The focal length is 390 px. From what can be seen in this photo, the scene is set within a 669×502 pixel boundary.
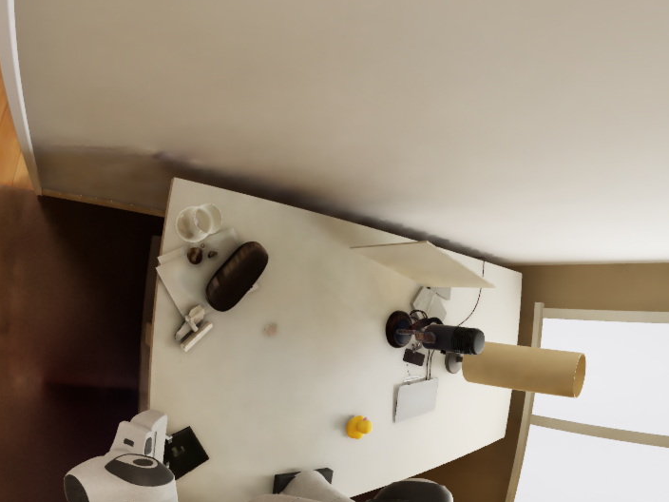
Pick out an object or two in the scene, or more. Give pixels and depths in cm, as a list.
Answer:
- microphone (394, 334): 111.0 cm
- clear glass container (210, 218): 75.0 cm
- desk lamp (531, 374): 102.6 cm
- dark oblong case (240, 269): 79.0 cm
- white paper sheets (186, 287): 75.8 cm

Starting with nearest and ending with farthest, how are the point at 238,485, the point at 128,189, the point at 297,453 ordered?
the point at 238,485 < the point at 297,453 < the point at 128,189

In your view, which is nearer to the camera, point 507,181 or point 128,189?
point 507,181

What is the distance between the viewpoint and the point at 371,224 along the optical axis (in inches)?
52.17

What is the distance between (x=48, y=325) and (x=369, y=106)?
51.49 inches

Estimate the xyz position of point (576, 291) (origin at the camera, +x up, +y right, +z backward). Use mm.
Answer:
(-180, 1153, -1611)

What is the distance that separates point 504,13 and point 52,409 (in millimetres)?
1640

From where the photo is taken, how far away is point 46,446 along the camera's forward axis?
1.047 meters

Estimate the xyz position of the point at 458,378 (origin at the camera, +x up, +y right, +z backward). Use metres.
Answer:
(-0.474, 0.466, -1.358)

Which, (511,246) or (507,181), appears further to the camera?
(511,246)

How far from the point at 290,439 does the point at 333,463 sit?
0.177 meters

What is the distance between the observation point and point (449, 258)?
0.902m

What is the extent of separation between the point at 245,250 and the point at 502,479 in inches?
72.01

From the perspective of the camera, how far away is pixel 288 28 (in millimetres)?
374

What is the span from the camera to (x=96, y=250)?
4.128 ft

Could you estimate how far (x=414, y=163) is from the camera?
2.400 feet

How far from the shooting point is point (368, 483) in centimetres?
105.1

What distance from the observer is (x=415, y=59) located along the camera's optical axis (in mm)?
409
